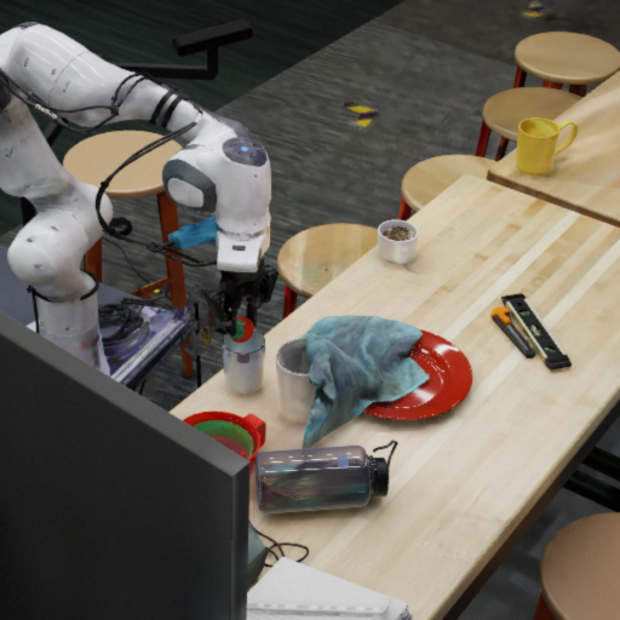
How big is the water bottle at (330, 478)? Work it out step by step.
Physical size ≈ 18.8 cm
Opposite edges: (255, 483), (376, 475)
Apparent size = √((376 − 255)² + (483 − 475)²) = 121 px
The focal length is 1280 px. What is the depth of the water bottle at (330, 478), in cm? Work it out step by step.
Depth = focal length × physical size ÷ apparent size = 1280 × 18.8 ÷ 121 = 198.9 cm
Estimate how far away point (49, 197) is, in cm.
230.4
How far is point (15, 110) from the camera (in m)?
2.186
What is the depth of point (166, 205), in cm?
343.6
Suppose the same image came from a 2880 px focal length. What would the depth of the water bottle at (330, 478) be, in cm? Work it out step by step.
Depth = focal length × physical size ÷ apparent size = 2880 × 18.8 ÷ 121 = 447.5 cm
